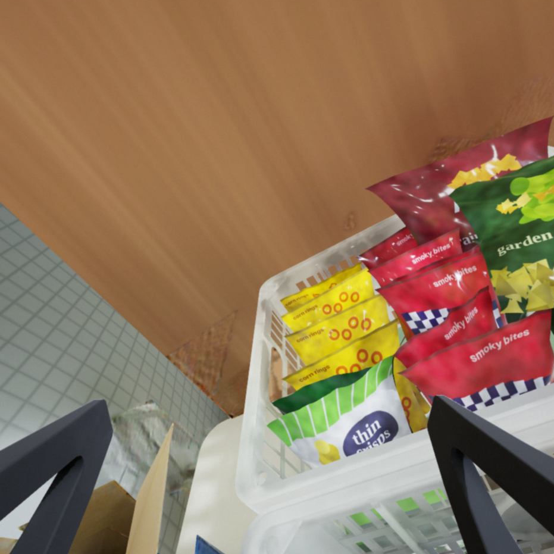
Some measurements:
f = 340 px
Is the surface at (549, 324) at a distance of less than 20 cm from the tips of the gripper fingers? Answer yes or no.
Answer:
no
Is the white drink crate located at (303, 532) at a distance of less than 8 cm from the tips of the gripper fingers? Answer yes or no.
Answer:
no
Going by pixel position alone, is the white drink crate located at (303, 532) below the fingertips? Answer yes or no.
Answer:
yes
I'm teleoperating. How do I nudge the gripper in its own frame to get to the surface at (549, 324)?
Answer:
right 20.0 cm, down 5.1 cm and forward 12.6 cm
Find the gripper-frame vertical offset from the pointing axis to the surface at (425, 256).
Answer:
down 5.1 cm
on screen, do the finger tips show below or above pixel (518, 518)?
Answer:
above
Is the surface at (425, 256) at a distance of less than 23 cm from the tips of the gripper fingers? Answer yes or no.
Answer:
no
